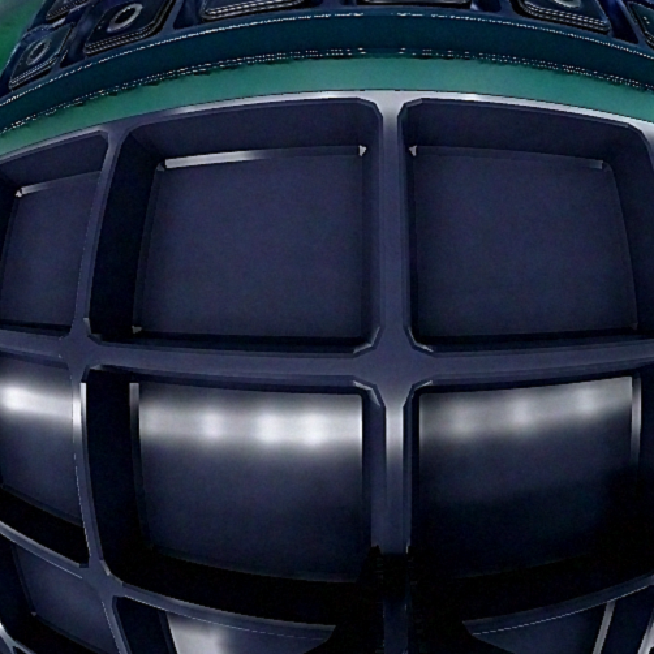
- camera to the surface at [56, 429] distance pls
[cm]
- 9.6 centimetres.
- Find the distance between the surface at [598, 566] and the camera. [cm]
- 6.5 centimetres.
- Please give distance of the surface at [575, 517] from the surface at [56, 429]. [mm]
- 149 millimetres.
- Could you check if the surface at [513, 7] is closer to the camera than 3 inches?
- No.
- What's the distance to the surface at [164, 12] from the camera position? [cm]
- 12.4 centimetres.
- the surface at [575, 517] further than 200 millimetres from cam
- No.
